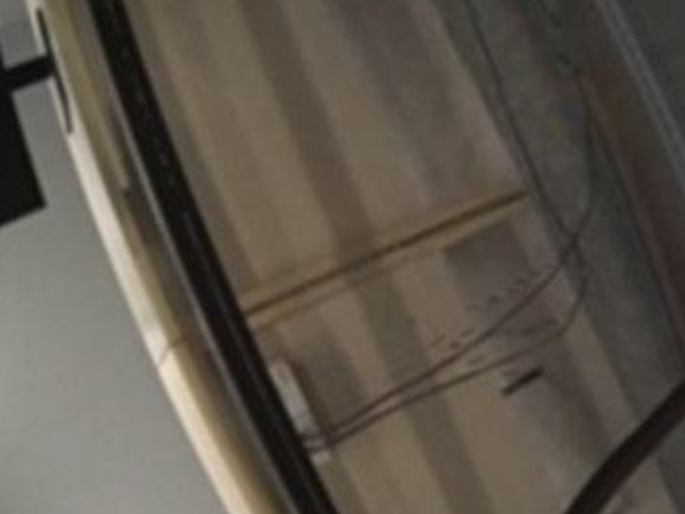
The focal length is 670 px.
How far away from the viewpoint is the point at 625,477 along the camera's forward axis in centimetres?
13.6

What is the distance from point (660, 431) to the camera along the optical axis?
13.9 centimetres

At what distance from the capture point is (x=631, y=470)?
136mm

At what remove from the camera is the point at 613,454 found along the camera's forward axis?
13.9 centimetres
